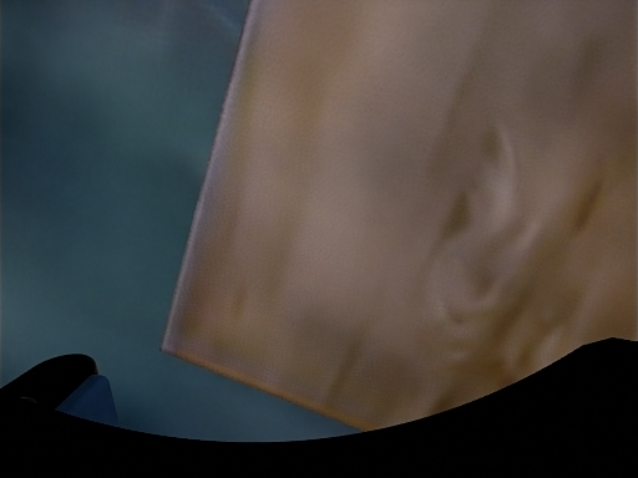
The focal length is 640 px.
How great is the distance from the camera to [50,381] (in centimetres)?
13.4

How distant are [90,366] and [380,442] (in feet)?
0.438

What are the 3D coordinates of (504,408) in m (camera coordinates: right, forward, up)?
(0.005, 0.017, -0.005)

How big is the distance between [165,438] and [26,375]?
0.447 feet

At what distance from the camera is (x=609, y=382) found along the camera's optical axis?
1.7 cm

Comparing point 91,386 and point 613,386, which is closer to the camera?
point 613,386

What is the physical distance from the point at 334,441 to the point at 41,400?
12.5cm

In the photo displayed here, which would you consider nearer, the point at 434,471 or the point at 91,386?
the point at 434,471

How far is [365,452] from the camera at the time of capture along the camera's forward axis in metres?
0.018

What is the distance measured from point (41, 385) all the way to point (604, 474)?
0.133 metres

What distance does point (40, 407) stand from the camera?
0.016m

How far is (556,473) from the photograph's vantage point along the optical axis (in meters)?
0.018

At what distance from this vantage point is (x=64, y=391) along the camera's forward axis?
129mm

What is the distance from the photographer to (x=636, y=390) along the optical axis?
0.017 meters

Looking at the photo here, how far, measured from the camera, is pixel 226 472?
1.7 centimetres

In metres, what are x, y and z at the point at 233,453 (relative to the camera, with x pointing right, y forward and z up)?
(-0.002, 0.017, -0.006)

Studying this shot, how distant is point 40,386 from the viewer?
13.2 centimetres

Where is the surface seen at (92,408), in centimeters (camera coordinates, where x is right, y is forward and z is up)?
(-4.6, 13.2, -3.5)
